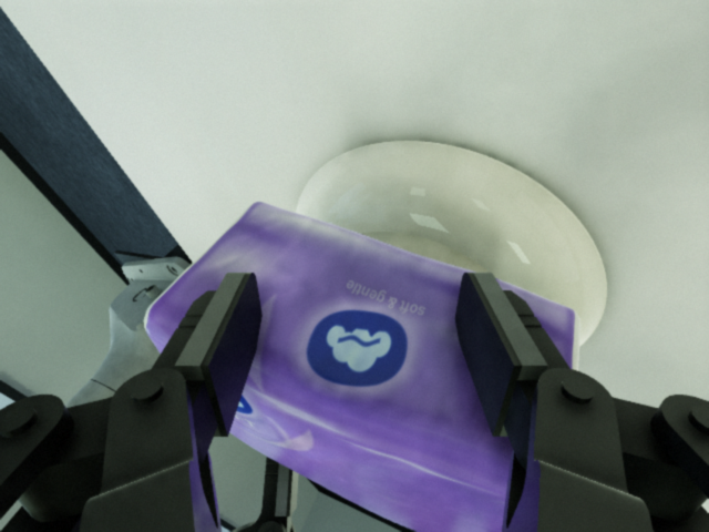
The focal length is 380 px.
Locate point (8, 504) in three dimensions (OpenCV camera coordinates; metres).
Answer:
(-0.049, 0.034, 0.054)

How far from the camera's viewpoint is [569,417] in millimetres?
62

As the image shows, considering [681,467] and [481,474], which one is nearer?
[681,467]

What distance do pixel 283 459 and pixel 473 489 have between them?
84 millimetres

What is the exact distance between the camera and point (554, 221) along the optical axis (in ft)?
0.52

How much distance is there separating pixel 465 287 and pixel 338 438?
5.4 centimetres

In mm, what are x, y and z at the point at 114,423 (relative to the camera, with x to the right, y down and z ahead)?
(-39, 25, 61)

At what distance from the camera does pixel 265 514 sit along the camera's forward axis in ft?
0.57

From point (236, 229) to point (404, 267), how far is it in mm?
61

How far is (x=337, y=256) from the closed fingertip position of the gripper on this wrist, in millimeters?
25

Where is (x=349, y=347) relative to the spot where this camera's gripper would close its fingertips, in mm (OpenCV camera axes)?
(-3, 13, 2)

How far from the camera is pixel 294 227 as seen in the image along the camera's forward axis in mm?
136

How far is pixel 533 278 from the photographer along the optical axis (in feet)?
0.54

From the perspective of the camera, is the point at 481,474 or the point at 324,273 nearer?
the point at 481,474

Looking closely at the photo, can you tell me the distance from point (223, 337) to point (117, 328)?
0.42 metres

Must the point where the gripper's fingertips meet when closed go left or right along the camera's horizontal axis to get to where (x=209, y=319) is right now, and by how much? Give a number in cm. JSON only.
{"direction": "left", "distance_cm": 3.4}

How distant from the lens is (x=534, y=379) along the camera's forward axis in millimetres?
75

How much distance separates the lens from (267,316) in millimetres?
114

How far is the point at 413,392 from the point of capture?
0.10 m

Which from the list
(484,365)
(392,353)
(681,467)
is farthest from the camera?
(392,353)

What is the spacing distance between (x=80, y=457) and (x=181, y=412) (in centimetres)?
1.7

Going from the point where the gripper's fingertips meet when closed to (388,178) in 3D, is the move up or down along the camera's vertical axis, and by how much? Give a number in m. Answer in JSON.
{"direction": "up", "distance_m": 0.050}

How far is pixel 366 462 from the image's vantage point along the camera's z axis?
0.11m

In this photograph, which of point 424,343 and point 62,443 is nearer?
point 62,443

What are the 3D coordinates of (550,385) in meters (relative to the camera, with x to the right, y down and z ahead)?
(0.035, 0.021, 0.068)

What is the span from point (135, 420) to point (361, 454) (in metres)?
0.07

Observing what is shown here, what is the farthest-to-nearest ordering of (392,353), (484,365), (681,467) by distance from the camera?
(392,353) > (484,365) > (681,467)
